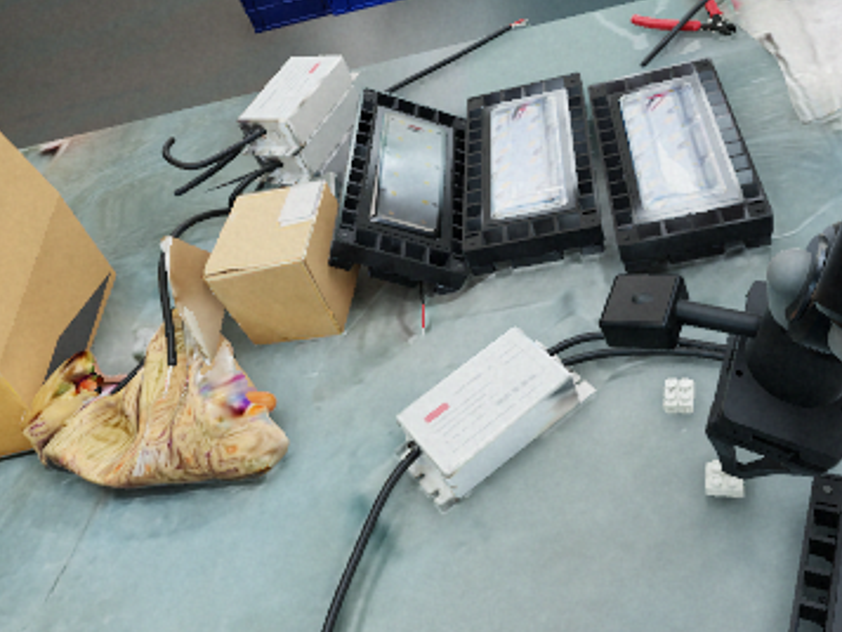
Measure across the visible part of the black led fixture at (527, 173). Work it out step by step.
Actual span ≈ 13.0 cm
Edges: (465, 183), (594, 164)
Span in pixels = √((594 − 465)² + (183 − 164)²) = 130 px
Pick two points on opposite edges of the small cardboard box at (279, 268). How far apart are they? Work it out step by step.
Actual span ≈ 15.1 cm
Edges: (267, 189), (291, 341)
Span in pixels = √((291 − 267)² + (341 − 189)²) = 154 px
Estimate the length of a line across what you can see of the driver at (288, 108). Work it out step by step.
Actual span ≈ 20.7 cm
Edges: (198, 169), (348, 69)
Span in pixels = √((348 − 198)² + (169 − 69)²) = 180 px
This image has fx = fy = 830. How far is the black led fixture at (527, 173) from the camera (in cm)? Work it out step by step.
Depth = focal length × actual span / span in pixels = 830 × 13.0 / 130 = 83.0 cm
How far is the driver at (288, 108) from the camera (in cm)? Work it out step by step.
Depth = focal length × actual span / span in pixels = 830 × 20.7 / 180 = 95.5 cm
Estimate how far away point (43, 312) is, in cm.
81.2
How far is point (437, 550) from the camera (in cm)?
60.1
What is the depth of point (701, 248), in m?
0.703
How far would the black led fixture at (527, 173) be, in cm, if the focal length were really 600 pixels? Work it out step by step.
Depth = focal length × actual span / span in pixels = 600 × 13.0 / 130 = 60.0 cm
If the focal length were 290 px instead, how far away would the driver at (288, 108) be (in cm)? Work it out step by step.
Depth = focal length × actual span / span in pixels = 290 × 20.7 / 180 = 33.4 cm
